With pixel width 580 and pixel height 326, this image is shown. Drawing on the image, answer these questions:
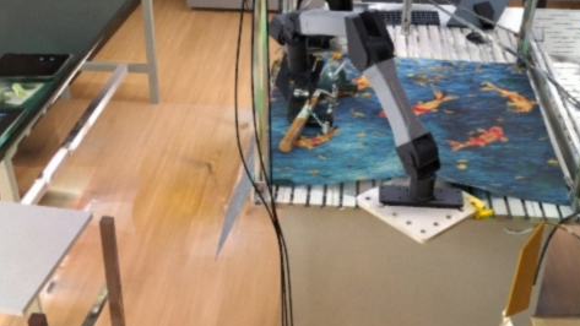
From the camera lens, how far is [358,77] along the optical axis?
2.57m

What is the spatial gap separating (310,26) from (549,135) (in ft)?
2.50

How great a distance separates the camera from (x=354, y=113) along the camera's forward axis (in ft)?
7.76

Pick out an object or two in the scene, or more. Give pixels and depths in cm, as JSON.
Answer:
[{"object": "hammer", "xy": [299, 125], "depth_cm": 222.0}]

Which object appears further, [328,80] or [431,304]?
[328,80]

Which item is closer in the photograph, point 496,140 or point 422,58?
point 496,140

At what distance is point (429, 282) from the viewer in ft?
6.99

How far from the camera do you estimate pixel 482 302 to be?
7.056ft

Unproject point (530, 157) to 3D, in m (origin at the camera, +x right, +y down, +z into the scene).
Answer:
(0.636, -0.014, 2.159)

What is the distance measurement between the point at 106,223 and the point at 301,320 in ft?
2.03

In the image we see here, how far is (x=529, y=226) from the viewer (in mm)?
2024

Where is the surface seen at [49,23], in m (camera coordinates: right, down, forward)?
(-0.873, -0.505, 2.940)

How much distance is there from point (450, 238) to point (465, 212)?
168mm

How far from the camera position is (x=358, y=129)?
228.2 cm

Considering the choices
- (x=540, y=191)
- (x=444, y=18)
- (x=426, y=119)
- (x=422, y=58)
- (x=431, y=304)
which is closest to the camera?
(x=540, y=191)

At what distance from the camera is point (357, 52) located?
1.89m

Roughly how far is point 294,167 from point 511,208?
55.0cm

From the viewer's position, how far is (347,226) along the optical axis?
2060mm
